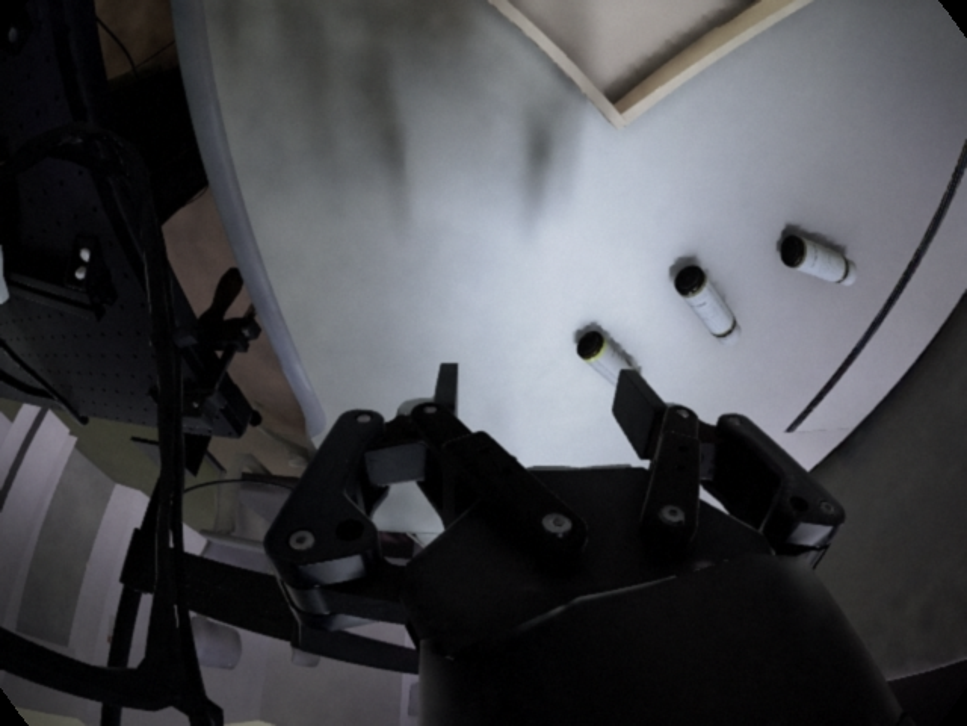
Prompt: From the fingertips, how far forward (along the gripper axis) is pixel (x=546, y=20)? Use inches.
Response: 1.7

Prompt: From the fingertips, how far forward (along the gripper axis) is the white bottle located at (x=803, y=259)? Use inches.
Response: 2.3

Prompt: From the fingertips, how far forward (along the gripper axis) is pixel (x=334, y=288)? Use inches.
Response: 4.9

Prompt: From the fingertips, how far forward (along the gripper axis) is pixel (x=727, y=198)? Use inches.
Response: 2.9

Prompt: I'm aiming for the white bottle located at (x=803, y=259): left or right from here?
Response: right

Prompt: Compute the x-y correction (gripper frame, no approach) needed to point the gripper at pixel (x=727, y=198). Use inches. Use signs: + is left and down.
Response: [-5.4, -3.5]

